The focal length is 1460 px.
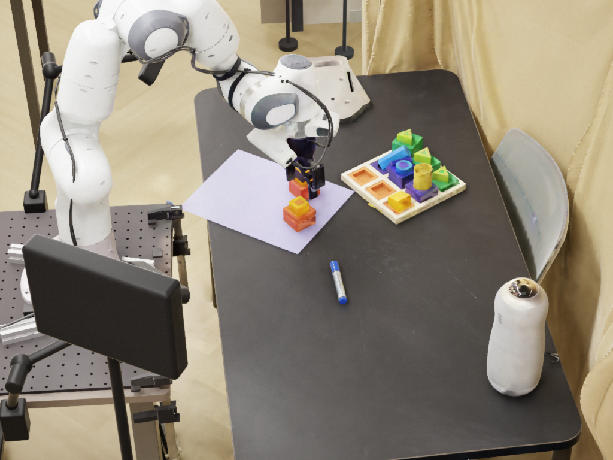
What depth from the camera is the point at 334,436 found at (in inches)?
113.14

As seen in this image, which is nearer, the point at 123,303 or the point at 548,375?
the point at 123,303

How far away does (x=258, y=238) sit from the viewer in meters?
3.327

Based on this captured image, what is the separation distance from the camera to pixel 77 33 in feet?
9.064

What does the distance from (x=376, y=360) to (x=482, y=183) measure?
0.643m

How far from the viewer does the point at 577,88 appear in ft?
11.186

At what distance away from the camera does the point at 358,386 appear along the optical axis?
9.762 ft

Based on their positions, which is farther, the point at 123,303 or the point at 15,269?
the point at 15,269

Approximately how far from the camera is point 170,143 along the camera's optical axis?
479.9cm

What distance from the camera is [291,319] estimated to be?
3127mm

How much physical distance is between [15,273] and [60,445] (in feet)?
2.449

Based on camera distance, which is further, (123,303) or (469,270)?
(469,270)

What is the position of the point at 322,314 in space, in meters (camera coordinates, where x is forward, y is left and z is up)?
(3.138, -0.034, -0.181)

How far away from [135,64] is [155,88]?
6.70 inches

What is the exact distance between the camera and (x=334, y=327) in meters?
3.106

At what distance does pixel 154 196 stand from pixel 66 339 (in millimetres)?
2481

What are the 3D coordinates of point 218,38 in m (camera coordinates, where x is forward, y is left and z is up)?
(2.861, 0.173, 0.375)
